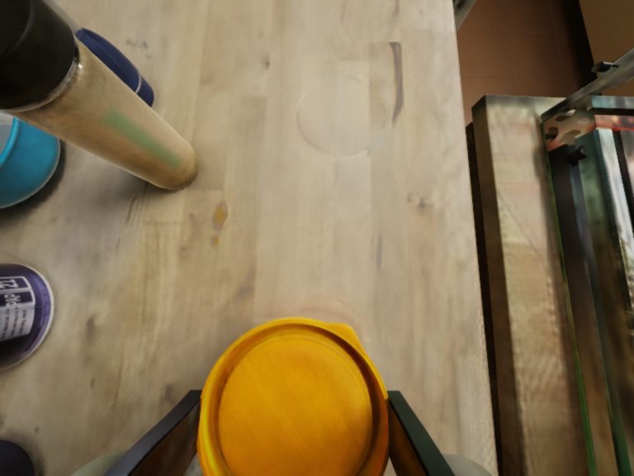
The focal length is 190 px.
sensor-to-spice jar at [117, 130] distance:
10.4 cm
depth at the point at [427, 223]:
16.8 cm
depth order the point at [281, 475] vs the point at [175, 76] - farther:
the point at [175, 76]
